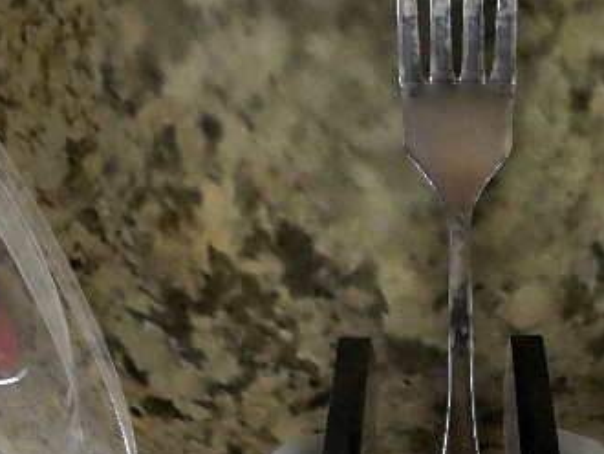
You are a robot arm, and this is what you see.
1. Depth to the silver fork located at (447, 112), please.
Around 121 millimetres.
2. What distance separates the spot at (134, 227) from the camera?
158 millimetres or so.
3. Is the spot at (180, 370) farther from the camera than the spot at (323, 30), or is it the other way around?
The spot at (180, 370) lies farther out.
